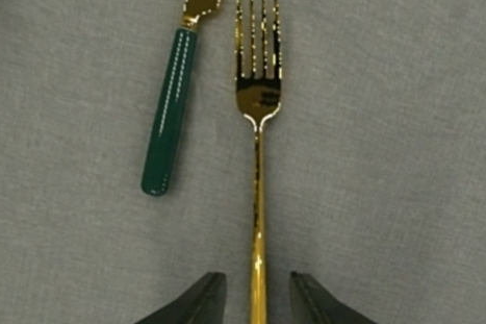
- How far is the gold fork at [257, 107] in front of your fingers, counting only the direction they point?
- 7.2 centimeters
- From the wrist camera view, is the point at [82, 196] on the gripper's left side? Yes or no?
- yes
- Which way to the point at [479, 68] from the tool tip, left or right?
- right
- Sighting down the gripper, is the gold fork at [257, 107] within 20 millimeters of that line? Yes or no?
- no
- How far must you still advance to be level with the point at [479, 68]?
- 8.7 centimeters
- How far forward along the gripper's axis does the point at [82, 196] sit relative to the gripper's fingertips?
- 5.5 centimeters
